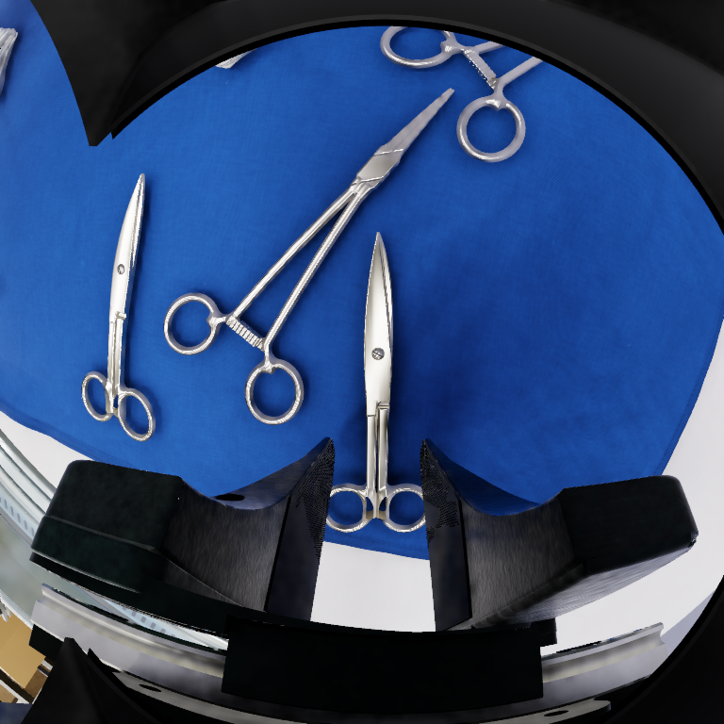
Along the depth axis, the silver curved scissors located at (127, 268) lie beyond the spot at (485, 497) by 2 in.
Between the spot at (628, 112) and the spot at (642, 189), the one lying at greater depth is the spot at (642, 189).
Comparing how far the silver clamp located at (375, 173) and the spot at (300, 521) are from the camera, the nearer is the spot at (300, 521).
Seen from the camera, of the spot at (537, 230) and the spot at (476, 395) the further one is the spot at (476, 395).
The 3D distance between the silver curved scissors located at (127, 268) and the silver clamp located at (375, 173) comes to 5 in.
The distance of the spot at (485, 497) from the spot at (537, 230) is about 4 in.
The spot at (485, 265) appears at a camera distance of 5 in.
